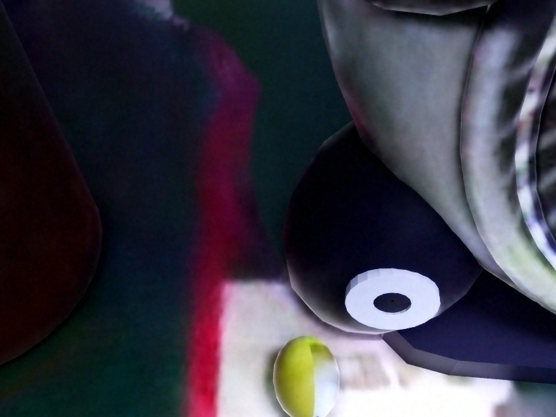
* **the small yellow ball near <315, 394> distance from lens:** 15.9 cm
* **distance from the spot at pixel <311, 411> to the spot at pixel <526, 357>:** 6.6 cm
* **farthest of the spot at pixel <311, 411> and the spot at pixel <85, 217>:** The spot at pixel <85, 217>
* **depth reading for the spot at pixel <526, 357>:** 17.0 cm
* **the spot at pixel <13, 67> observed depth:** 13.7 cm
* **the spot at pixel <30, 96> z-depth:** 14.6 cm
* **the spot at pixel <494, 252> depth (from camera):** 13.5 cm
